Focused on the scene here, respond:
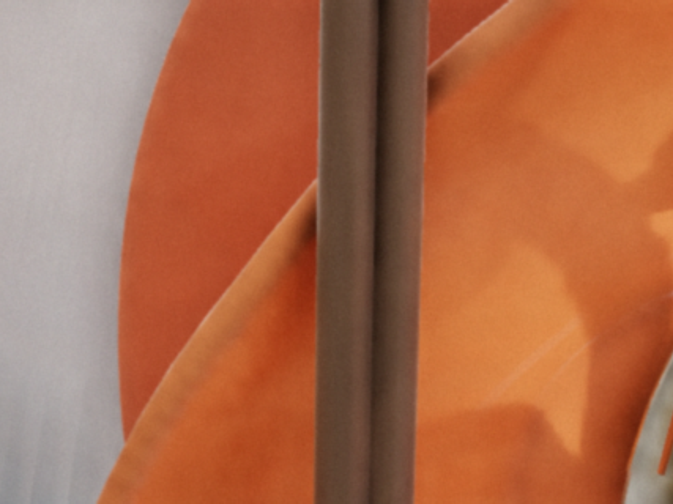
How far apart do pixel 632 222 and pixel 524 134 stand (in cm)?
4.0

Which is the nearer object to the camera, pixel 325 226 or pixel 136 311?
pixel 325 226

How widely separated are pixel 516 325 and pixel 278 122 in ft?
0.168

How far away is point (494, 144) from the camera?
0.067 m

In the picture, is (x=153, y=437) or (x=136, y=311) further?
(x=136, y=311)

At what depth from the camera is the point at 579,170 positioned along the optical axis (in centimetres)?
8.2

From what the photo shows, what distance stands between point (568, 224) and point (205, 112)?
60 mm

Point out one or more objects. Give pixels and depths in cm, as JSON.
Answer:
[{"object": "brown chopsticks", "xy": [372, 363], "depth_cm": 5.8}]

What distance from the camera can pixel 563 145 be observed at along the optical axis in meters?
0.075

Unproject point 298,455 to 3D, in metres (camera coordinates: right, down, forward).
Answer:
(-0.005, 0.026, 0.089)

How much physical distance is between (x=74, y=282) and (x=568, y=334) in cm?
10.7

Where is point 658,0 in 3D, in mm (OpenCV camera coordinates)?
(27, -21, 60)

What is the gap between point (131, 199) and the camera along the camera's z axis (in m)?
0.119

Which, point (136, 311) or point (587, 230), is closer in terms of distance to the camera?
point (587, 230)

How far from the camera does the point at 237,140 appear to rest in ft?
0.391

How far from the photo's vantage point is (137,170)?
4.61 inches

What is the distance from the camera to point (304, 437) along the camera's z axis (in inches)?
3.45

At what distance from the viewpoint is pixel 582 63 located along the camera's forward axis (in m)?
0.063
